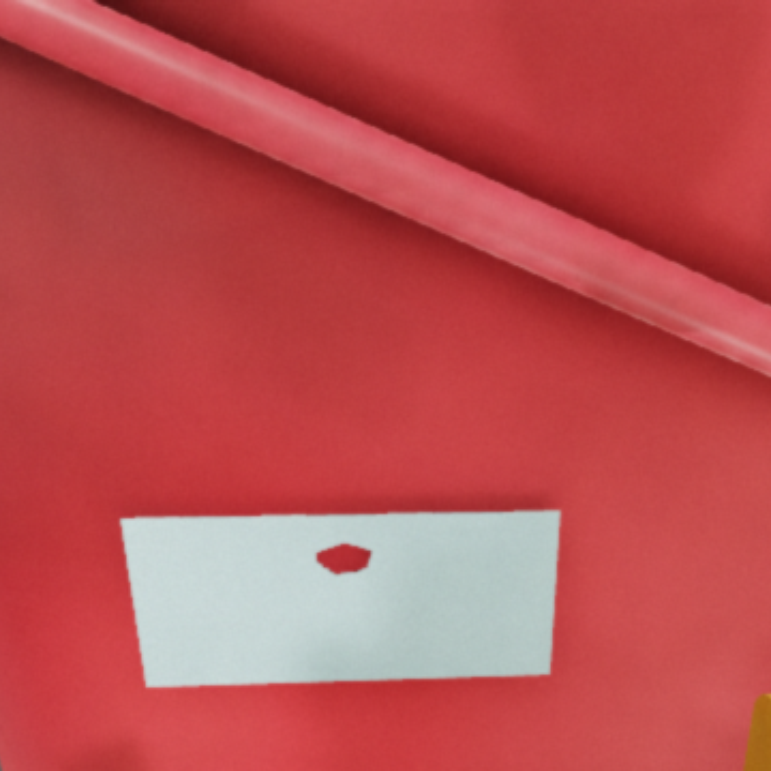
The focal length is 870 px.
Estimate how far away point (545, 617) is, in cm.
12.7
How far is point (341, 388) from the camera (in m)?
0.114
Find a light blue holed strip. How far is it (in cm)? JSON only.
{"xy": [243, 587], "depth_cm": 12.3}
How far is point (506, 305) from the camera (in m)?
0.111
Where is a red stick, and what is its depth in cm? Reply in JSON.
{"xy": [292, 114], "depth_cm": 9.4}
